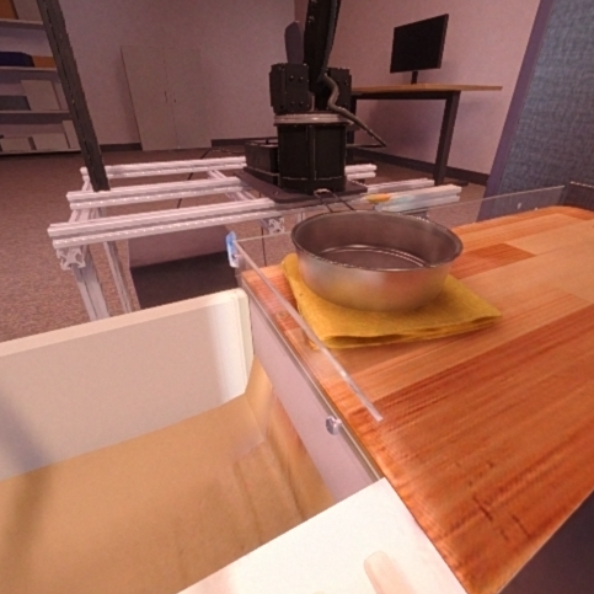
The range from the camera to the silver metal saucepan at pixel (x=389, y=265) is 0.22 m.
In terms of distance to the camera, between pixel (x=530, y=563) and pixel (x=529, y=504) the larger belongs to pixel (x=529, y=504).
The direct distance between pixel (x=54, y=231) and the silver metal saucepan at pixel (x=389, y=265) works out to 0.31 m.
